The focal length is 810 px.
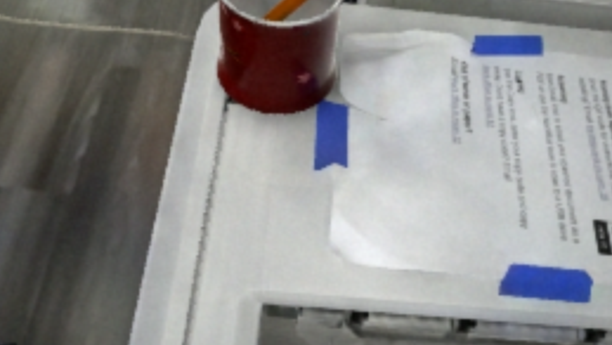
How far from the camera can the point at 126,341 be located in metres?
1.541

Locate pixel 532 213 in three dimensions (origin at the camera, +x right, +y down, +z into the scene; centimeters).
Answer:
(15.8, 2.9, 56.1)

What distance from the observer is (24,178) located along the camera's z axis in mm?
1725

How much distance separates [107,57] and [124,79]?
3.12 inches

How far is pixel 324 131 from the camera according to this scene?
59.0 cm

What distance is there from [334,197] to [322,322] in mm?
83

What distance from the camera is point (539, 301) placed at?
52.3 cm

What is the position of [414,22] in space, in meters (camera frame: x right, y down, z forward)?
(0.091, -0.125, 0.663)

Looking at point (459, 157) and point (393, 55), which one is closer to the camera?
point (459, 157)

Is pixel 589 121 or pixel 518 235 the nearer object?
pixel 518 235

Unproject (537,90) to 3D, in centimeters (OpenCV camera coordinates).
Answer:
(18.3, -6.4, 62.9)

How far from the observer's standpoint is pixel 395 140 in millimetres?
589

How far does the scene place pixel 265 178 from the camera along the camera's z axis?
22.16 inches

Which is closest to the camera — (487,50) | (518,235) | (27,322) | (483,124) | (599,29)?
(518,235)

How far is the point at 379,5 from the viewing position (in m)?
0.697

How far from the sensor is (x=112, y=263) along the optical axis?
162.9 cm

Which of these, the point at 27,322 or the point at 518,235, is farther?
the point at 27,322

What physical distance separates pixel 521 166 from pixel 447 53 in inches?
4.46

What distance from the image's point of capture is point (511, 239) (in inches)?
21.56

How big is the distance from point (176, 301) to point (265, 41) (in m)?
0.176

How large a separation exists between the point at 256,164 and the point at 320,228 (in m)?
0.067

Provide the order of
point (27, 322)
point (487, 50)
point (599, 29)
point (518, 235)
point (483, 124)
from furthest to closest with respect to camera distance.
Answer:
point (27, 322) > point (599, 29) > point (487, 50) > point (483, 124) > point (518, 235)

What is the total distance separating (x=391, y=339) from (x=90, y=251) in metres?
1.182
